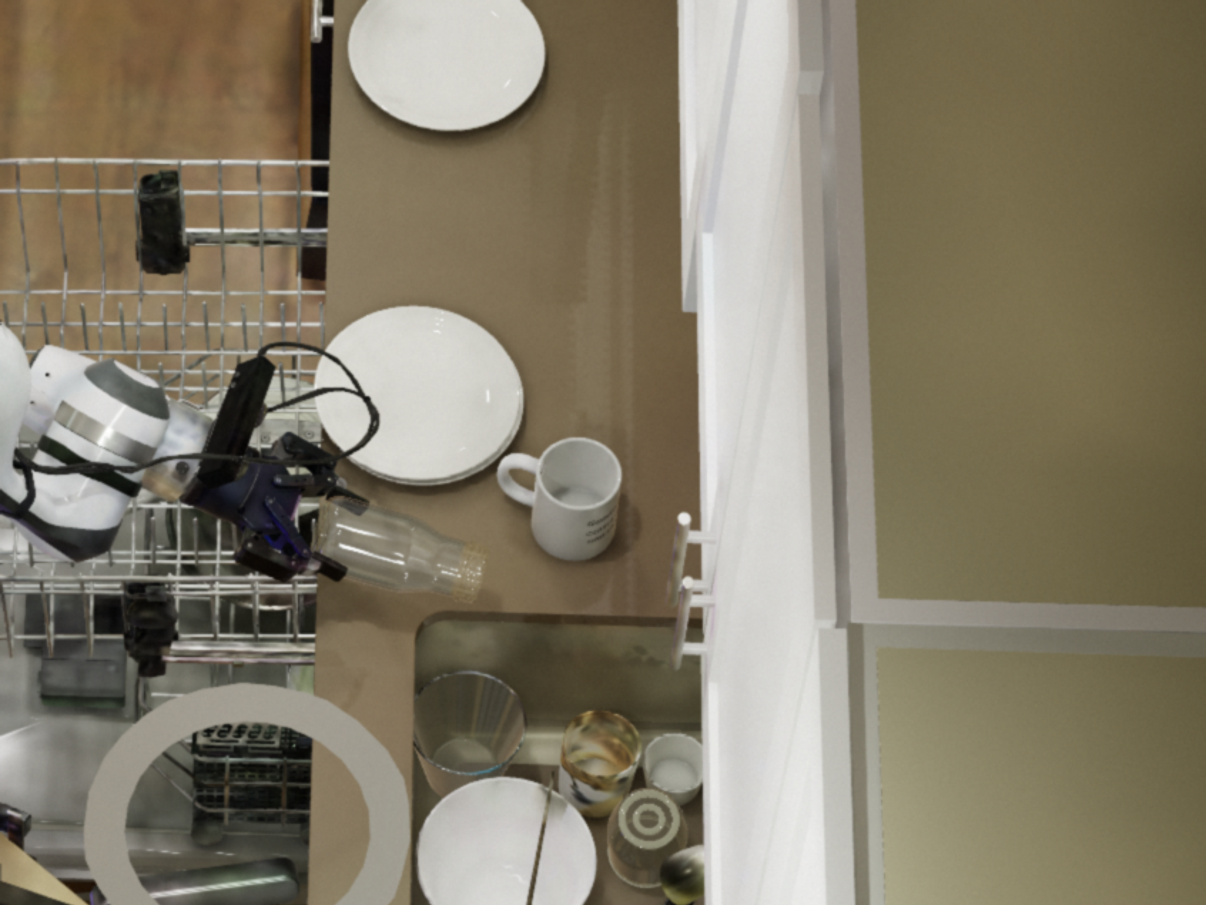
Judging by the image, how wide do you think the glass jar seen at [397, 536] is (cm)? Number only. 7
Longest visible extent of the glass jar seen at [397, 536] (cm)? Number only. 16
